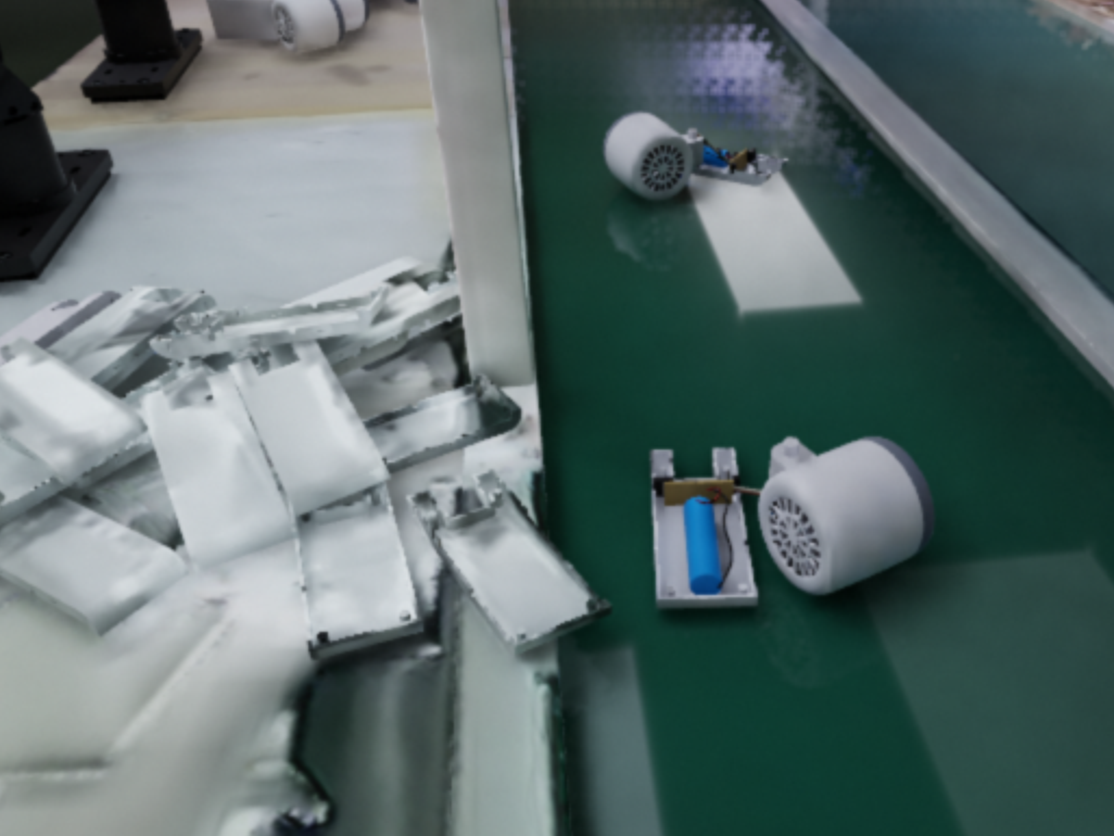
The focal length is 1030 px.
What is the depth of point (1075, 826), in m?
0.35
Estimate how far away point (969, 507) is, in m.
0.48
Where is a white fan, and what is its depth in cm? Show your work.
Pixel: (839, 520)
Opposite edges: (760, 515), (933, 515)
Size in the image = 933 − 760 = 173 px
Real size ≈ 7.1 cm
Depth = focal length × real size / size in the image = 1030 × 7.1 / 173 = 42.3 cm
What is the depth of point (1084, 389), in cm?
56.8
